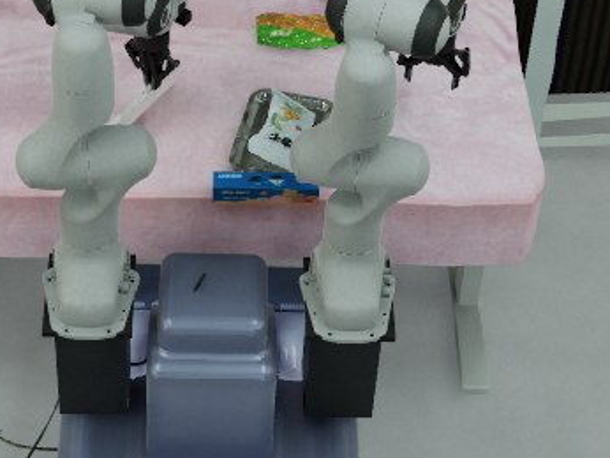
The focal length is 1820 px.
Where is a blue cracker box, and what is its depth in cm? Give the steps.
Position in the image: (231, 189)
Edges: (211, 187), (318, 190)
Size in pixels = √((318 − 211)² + (190 − 187)²) = 107 px
Real size ≈ 21.7 cm
Depth = focal length × real size ÷ size in pixels = 1820 × 21.7 ÷ 107 = 369.1 cm
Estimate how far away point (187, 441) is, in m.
3.582
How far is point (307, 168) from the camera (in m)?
3.289
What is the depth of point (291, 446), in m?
3.704
